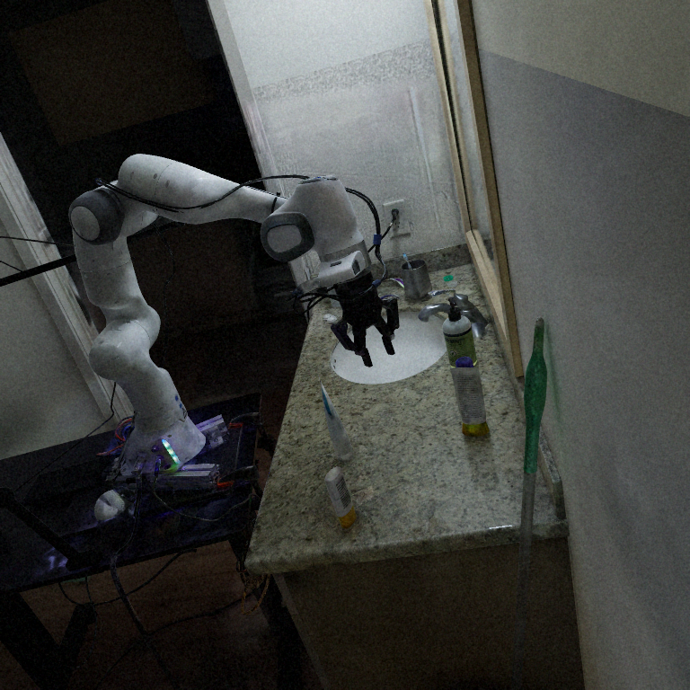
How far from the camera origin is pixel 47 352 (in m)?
2.309

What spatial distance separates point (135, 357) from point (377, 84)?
1.080 m

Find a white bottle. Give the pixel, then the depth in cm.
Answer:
(338, 491), 104.0 cm

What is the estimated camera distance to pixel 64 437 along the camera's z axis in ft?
8.235

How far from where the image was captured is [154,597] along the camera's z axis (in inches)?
87.02

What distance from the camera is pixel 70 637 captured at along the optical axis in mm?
2059

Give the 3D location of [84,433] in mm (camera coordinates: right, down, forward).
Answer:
(-1094, 371, 2491)

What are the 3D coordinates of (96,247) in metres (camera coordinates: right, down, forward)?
(-0.523, -0.205, 1.250)

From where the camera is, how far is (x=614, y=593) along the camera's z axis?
67.7 centimetres

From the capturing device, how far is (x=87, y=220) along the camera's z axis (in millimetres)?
1134

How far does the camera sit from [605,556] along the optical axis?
2.257ft

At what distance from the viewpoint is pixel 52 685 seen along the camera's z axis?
73.46 inches

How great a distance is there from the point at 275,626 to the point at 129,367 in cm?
99.3

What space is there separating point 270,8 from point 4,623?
1940 mm

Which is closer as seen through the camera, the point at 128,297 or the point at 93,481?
the point at 128,297

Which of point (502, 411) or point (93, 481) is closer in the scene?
point (502, 411)

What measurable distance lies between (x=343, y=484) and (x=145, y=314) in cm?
66.7

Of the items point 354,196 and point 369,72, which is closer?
point 369,72
